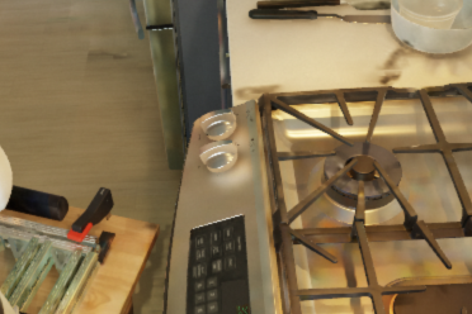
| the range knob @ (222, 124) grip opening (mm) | 55 |
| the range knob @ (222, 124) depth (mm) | 990 |
